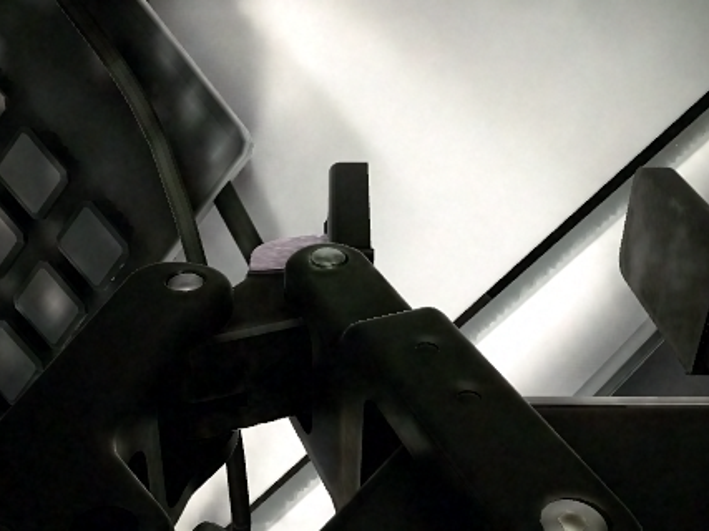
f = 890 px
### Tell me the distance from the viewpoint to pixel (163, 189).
roughly 8.1 inches

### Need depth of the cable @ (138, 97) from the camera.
roughly 7.7 inches

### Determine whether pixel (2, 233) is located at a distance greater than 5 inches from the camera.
yes

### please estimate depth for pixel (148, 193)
roughly 8.1 inches

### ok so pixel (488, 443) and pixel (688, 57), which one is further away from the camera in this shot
pixel (688, 57)

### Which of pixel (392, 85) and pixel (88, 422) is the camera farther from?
pixel (392, 85)

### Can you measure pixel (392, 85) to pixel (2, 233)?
roughly 4.1 inches

